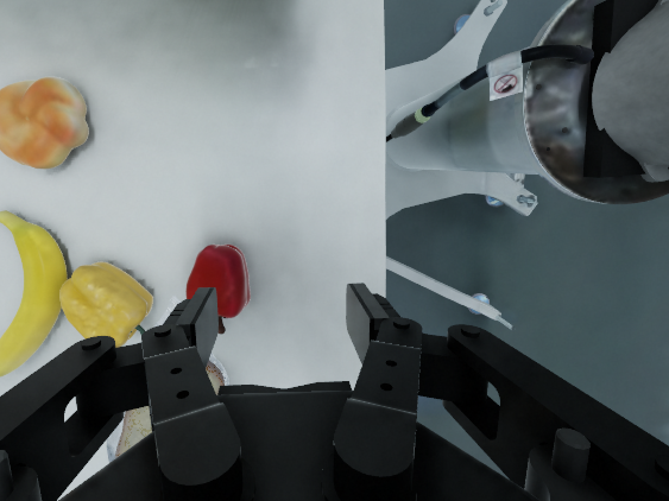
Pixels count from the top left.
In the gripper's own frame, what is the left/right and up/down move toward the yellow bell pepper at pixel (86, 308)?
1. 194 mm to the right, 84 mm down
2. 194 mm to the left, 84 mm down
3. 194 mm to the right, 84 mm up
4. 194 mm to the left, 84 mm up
2.
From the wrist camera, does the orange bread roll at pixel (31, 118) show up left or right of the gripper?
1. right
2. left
2.
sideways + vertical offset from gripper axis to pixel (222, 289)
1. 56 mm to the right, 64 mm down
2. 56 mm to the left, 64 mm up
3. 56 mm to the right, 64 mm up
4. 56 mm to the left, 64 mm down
4.
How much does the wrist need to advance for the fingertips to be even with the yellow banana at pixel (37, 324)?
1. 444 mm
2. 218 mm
2.
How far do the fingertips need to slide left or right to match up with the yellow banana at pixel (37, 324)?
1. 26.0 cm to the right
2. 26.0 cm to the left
2.
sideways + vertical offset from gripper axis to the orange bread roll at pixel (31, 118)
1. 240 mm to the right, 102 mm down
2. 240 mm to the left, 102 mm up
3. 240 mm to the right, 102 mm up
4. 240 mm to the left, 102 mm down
2.
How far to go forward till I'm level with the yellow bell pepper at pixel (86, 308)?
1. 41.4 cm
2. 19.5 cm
2.
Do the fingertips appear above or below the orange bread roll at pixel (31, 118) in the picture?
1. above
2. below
2.
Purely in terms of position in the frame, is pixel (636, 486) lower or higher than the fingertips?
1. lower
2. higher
1.
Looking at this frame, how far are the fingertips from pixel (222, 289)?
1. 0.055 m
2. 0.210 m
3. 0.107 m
2.
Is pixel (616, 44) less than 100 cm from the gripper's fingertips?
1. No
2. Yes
2.
